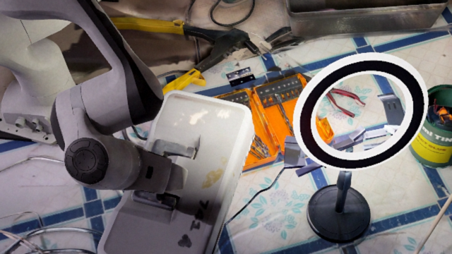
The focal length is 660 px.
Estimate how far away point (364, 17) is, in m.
1.630
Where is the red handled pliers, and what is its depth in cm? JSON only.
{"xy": [344, 92], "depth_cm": 158.3}
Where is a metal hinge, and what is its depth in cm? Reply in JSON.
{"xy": [241, 76], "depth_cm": 163.3}
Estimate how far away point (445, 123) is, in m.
1.337
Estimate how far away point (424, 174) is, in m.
1.466
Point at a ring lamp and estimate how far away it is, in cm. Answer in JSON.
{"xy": [328, 221], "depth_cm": 139.4}
